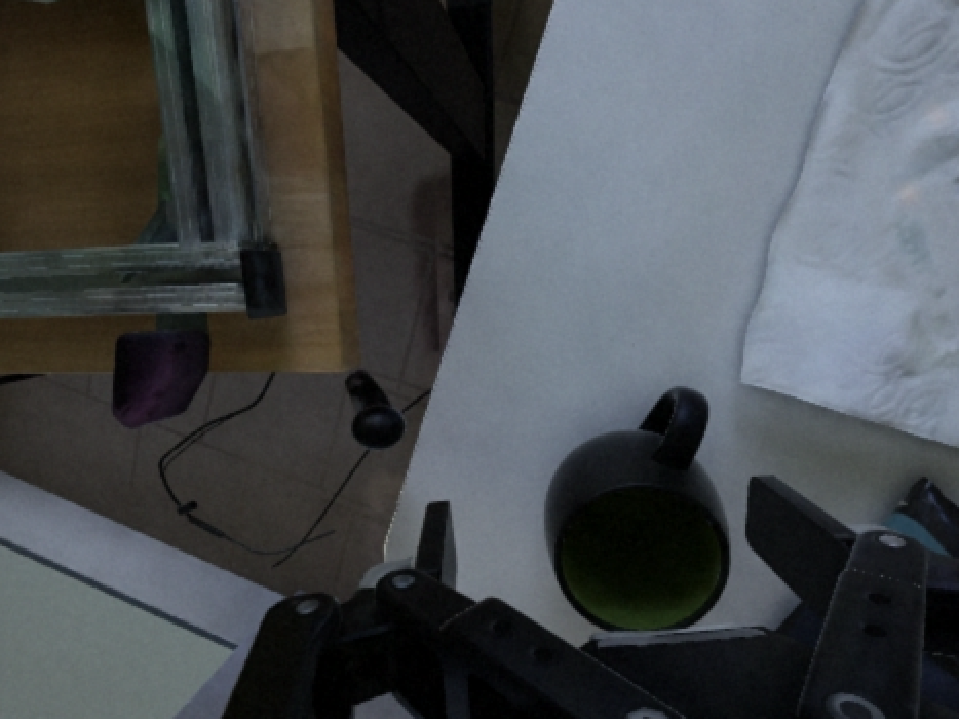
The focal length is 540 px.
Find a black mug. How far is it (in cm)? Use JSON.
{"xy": [635, 545], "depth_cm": 37.5}
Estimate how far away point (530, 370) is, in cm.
37.6
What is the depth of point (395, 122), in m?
1.06
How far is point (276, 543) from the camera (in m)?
1.35
